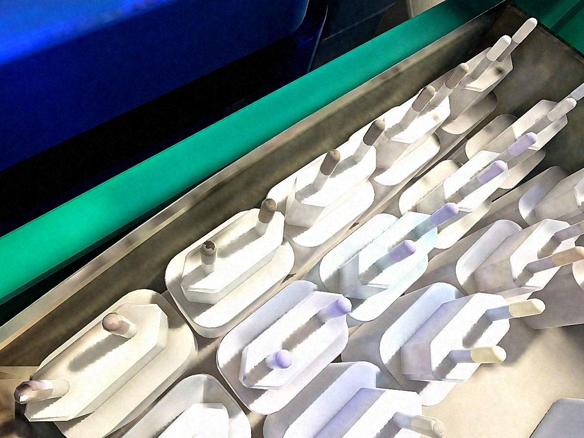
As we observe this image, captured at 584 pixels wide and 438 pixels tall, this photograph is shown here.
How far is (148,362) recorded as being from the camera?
104 millimetres

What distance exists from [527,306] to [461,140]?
5.62 inches

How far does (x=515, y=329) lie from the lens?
0.582ft

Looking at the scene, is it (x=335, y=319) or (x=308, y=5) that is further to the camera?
(x=308, y=5)

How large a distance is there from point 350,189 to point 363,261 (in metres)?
0.03

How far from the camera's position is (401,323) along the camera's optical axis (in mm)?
125

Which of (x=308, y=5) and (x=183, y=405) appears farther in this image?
(x=308, y=5)

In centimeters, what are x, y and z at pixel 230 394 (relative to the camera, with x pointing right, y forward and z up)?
(-2.4, 14.4, -6.8)

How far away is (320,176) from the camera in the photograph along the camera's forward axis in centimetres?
10.9

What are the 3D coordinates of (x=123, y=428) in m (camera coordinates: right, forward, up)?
(-0.061, 0.133, -0.076)

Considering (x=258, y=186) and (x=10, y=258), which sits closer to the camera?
(x=10, y=258)

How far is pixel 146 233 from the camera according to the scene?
9.6 cm

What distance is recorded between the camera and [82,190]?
180 mm

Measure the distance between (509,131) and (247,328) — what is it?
0.12 meters

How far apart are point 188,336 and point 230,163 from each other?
54 millimetres

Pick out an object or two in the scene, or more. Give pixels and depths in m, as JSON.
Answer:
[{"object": "packed charger", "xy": [104, 391], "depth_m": 0.087}]

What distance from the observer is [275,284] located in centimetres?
12.3

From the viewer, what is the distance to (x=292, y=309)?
0.10 m
